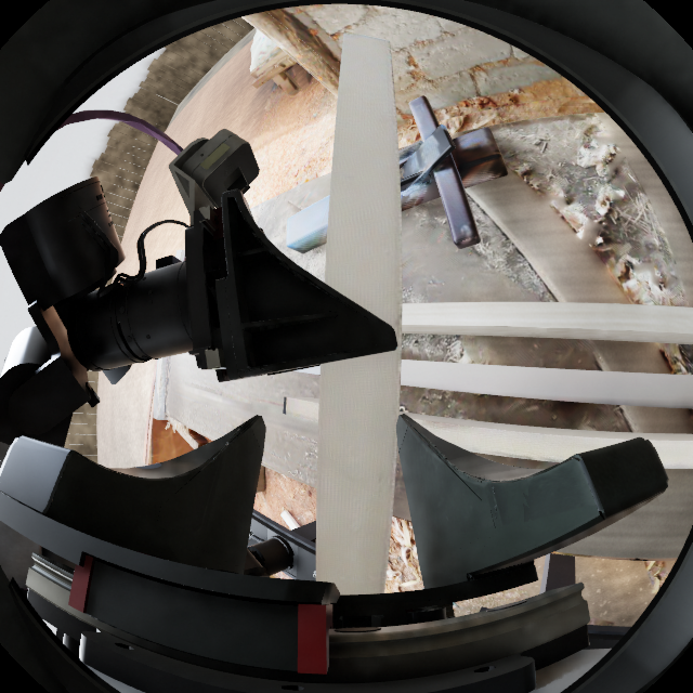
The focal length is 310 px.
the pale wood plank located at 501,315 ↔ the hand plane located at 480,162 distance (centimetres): 19.9
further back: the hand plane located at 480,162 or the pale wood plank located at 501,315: hand plane
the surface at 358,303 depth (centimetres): 17.1
